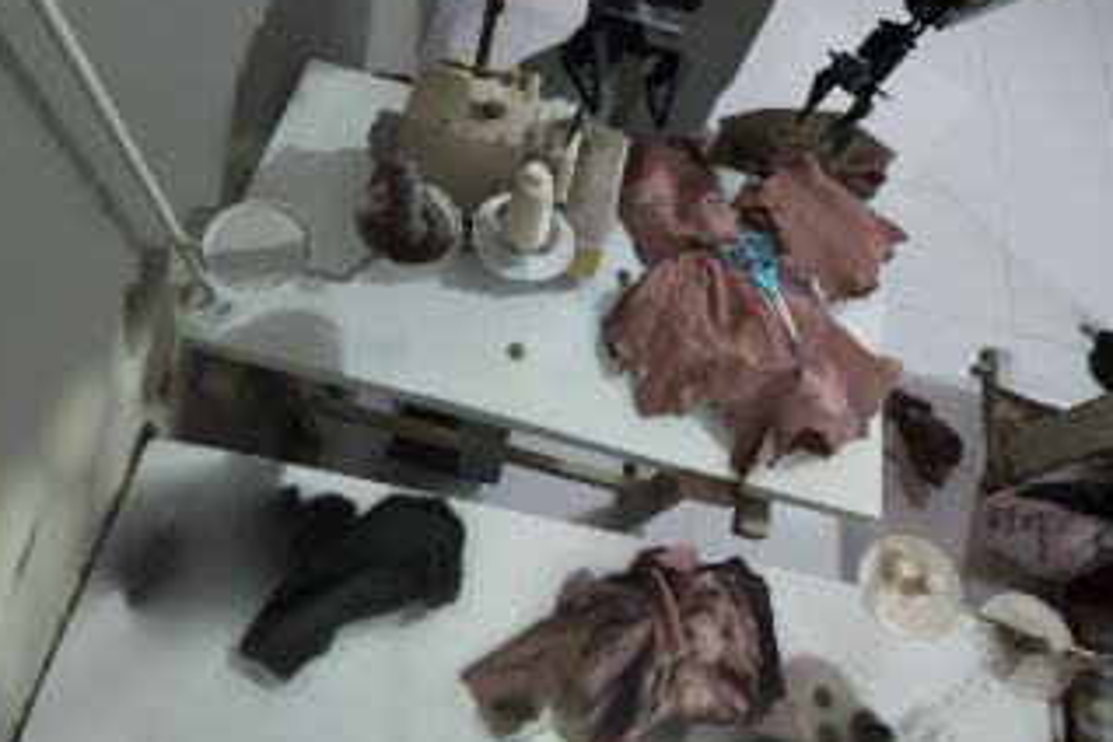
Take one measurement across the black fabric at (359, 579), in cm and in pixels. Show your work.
True size ~ 26.7 cm
Opposite edges: (245, 634), (465, 529)
Size in the image = sqrt((465 - 245)**2 + (634 - 529)**2) = 244 px
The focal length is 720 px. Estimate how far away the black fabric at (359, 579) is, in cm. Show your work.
Distance = focal length * true size / size in the image = 720 * 26.7 / 244 = 78.8 cm
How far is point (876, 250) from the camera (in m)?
1.078
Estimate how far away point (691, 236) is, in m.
1.061
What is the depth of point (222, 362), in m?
0.968
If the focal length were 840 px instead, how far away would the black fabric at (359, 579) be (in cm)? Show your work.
Distance = focal length * true size / size in the image = 840 * 26.7 / 244 = 91.9 cm
